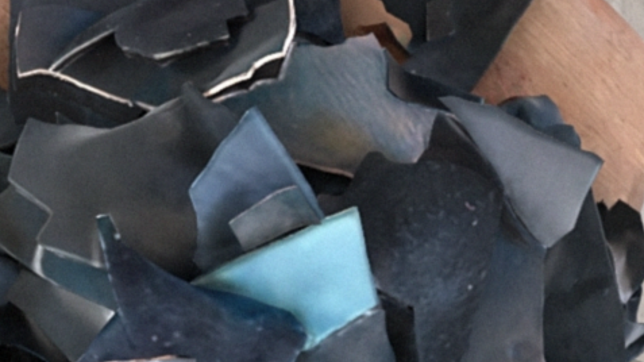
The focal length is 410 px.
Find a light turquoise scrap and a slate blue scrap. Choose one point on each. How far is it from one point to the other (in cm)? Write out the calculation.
Light turquoise scrap: pixel (338, 273), depth ~ 9.5 cm
Slate blue scrap: pixel (224, 199), depth ~ 8.8 cm
Difference in the image plane ~ 3.1 cm
Depth difference = 9.5 - 8.8 = 0.7 cm
Straight-line distance = sqrt(difference in the image plane**2 + depth difference**2) = sqrt(3.1**2 + 0.7**2) = 3.2 cm
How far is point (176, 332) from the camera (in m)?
0.086
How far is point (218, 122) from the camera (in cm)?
10.9
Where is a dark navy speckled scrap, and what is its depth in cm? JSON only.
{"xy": [238, 337], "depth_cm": 8.7}
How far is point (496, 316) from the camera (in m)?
0.117
